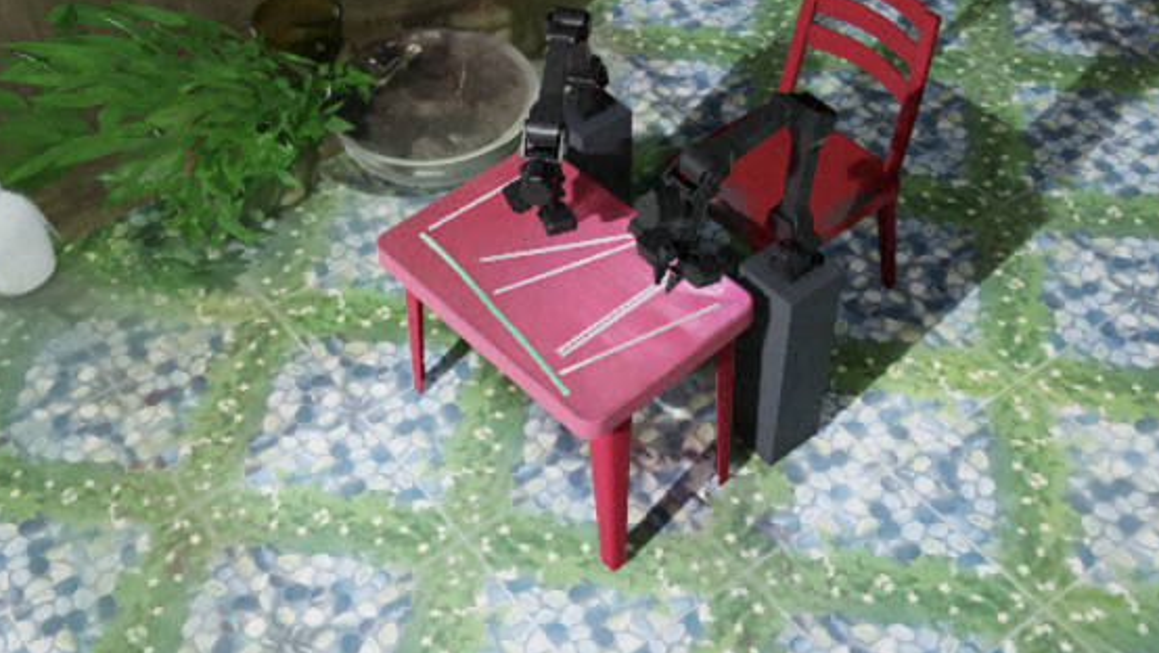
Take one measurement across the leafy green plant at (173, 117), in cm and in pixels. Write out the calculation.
Real span: about 45.9 cm
Opposite edges: (158, 202), (192, 14)
Apparent span = sqrt((192 - 158)^2 + (202 - 14)^2) = 191 px
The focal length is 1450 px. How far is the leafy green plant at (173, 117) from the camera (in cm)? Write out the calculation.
Depth = focal length * real span / apparent span = 1450 * 45.9 / 191 = 348.5 cm
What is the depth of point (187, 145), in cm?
328.3
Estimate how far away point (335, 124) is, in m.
3.38
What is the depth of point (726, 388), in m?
2.81
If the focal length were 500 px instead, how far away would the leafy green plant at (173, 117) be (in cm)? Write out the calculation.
Depth = focal length * real span / apparent span = 500 * 45.9 / 191 = 120.2 cm
